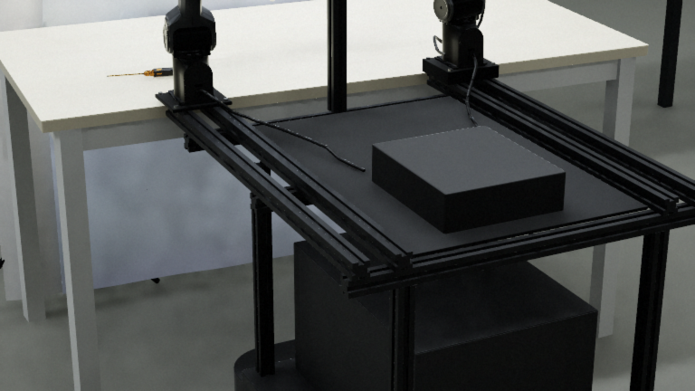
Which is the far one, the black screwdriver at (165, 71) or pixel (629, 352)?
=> pixel (629, 352)
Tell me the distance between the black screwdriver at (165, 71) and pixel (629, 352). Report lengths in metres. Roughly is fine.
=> 1.3
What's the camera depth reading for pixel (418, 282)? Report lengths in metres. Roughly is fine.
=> 2.1
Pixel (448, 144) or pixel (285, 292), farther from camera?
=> pixel (285, 292)
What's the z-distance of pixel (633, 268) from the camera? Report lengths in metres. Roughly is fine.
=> 3.8
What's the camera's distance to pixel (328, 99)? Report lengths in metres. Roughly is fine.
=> 2.8
